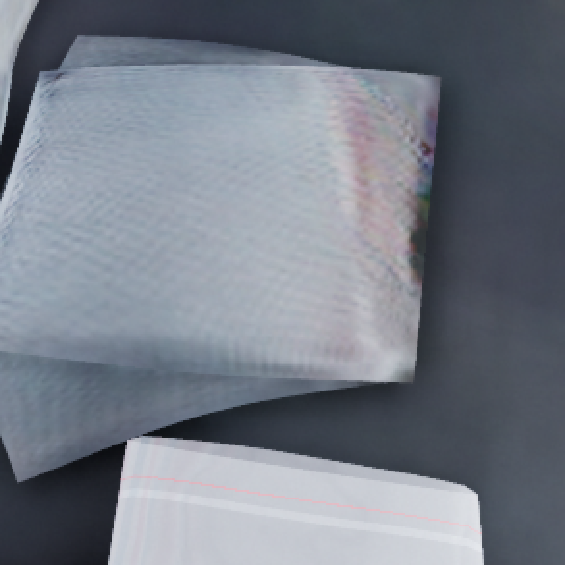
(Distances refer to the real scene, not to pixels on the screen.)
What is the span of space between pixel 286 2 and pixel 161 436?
12.3 cm

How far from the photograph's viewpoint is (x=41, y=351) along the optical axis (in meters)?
0.120

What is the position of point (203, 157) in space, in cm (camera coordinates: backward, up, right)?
(-12.1, 2.8, -1.7)

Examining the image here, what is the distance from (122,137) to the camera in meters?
0.125

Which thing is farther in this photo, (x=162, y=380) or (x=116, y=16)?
(x=116, y=16)

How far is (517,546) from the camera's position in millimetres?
109

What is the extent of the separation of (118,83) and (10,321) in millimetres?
62

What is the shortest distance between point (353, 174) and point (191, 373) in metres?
0.055

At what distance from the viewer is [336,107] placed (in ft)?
0.408

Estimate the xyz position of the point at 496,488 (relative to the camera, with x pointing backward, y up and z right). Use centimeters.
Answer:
(-11.3, -4.5, 4.8)

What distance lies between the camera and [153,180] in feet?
0.397

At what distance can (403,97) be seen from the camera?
0.127 meters

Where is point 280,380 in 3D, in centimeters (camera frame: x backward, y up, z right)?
(-11.9, -2.1, 0.0)

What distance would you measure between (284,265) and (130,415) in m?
0.047

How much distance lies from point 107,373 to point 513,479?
9.5cm

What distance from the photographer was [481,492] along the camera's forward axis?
113 mm

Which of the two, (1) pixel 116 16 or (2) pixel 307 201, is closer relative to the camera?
(2) pixel 307 201

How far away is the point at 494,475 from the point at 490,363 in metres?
0.025

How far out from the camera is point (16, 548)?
117 millimetres

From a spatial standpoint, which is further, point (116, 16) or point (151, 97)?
point (116, 16)

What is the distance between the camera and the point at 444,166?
0.438ft
